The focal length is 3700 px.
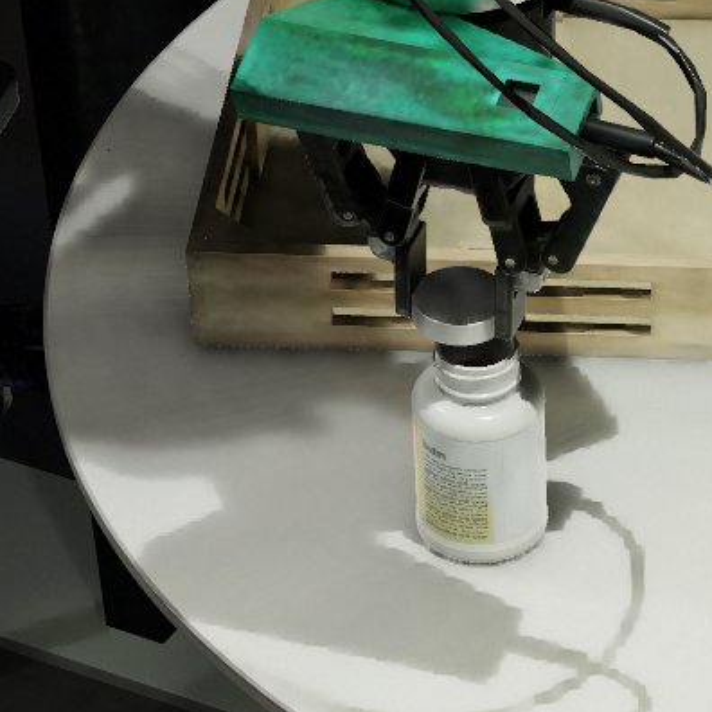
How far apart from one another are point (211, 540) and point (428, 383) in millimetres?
125

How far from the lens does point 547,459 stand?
1650mm

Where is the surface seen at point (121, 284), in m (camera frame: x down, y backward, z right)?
(-0.034, -1.771, -0.112)

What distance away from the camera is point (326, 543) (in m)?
1.610

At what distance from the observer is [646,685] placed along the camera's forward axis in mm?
1527

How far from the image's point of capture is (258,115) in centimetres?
139.3

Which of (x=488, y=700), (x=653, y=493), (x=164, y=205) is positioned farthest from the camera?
(x=164, y=205)

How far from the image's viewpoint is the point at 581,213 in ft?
4.846

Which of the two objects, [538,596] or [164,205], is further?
[164,205]

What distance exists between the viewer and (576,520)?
63.58 inches

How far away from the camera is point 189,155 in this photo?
185.8 cm

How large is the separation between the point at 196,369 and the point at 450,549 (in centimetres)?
18.5

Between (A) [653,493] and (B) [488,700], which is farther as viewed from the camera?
(A) [653,493]

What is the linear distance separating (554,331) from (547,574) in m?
0.156

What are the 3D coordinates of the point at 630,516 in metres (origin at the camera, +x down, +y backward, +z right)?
(0.070, -1.615, 0.120)

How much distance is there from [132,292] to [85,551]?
1582 millimetres

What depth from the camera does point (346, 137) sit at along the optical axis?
4.546ft
